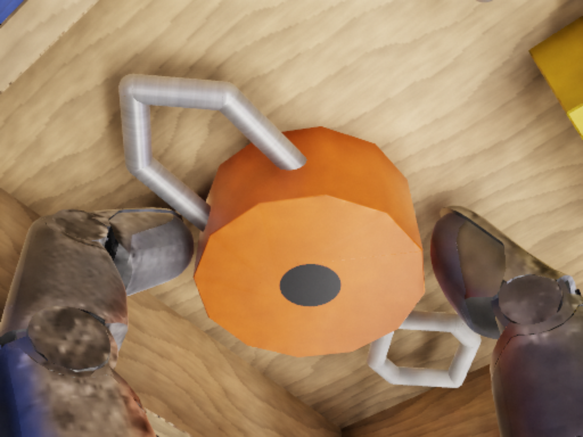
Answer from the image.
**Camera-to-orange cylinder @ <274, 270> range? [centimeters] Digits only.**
12.5

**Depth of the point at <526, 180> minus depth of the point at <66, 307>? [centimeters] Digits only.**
4.4

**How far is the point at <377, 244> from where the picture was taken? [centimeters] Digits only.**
12.0

